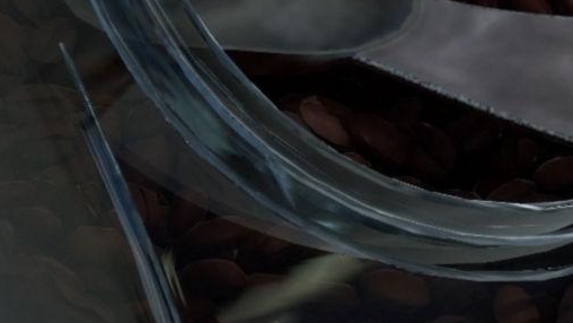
Question: Estimate the distance between the camera and point (186, 75).
Options: 0.521 meters | 0.349 meters | 0.777 meters
Answer: 0.521 meters

Question: Report the depth value at point (484, 162).
Options: 0.422 meters | 0.597 meters | 0.211 meters | 0.299 meters
Answer: 0.597 meters

Question: Depth estimate for point (470, 92), please.
Options: 0.256 meters | 0.381 meters | 0.844 meters | 0.567 meters
Answer: 0.567 meters

Question: Using depth, how far is point (470, 92) from point (530, 96)?
Answer: 0.009 meters

Question: Camera-to-point (452, 32) range?
Options: 1.960 meters | 0.317 meters | 1.068 meters | 0.582 meters
Answer: 0.582 meters

Question: How far is point (530, 96) from where the picture was taken?
Options: 0.328 meters | 1.673 meters | 0.564 meters | 0.972 meters
Answer: 0.564 meters

Question: How far away does point (487, 194) sit from the point where this was shot?
Options: 1.247 meters | 0.585 meters | 2.658 meters
Answer: 0.585 meters

